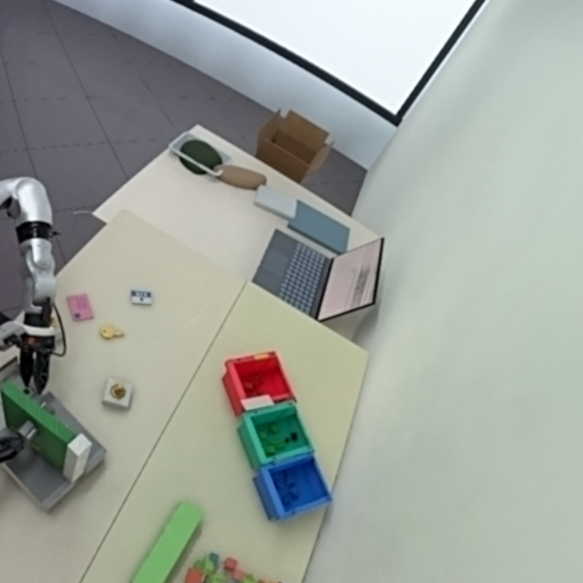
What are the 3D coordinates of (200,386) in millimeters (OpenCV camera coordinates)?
(-192, 204, 982)

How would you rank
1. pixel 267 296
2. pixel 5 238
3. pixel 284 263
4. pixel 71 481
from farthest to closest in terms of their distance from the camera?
pixel 5 238, pixel 284 263, pixel 267 296, pixel 71 481

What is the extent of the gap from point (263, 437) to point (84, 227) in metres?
1.506

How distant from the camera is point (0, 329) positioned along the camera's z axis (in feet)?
2.200

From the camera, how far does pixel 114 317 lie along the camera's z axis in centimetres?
98.1

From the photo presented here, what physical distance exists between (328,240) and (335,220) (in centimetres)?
14.1

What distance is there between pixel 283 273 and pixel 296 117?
3.053 feet

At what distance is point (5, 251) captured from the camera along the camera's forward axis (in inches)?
68.40

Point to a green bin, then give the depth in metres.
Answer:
(283,414), 0.983 metres

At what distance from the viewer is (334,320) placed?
1.507 m

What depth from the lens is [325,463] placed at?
1008 mm

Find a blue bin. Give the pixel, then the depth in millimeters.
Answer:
[319, 491], 947 millimeters

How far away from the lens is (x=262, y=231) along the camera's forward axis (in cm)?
160.7

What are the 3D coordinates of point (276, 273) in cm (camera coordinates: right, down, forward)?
(-4.6, -5.8, 149.1)

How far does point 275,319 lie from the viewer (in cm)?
119.6

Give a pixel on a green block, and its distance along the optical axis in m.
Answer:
[165,542], 0.711 m

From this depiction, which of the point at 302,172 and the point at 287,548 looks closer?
the point at 287,548

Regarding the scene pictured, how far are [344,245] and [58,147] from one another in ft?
5.367

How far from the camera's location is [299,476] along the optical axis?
0.956 meters

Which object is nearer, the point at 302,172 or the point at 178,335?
the point at 178,335
